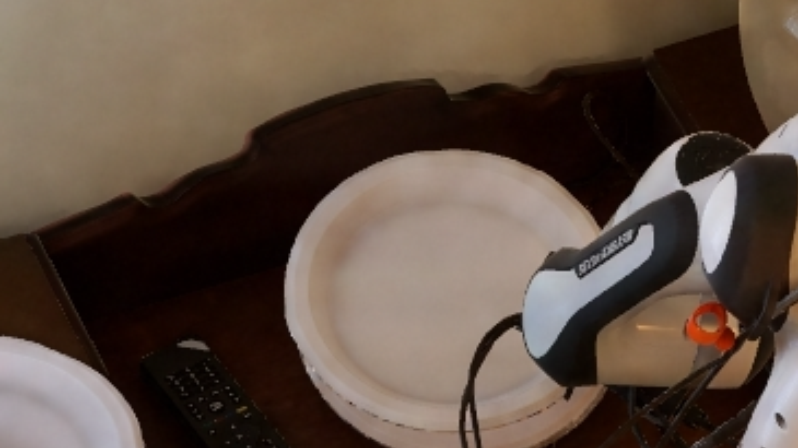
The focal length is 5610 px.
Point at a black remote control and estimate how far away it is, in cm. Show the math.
Pixel: (226, 433)
Edge pixels: (192, 441), (249, 396)
Size in pixels = √((249 − 192)² + (441 − 396)²) = 73 px
Real size ≈ 5.9 cm
Depth = focal length × real size ÷ size in pixels = 5610 × 5.9 ÷ 73 = 453.4 cm
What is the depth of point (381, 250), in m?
4.397
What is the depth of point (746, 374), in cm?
404.1
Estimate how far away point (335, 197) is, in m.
4.397
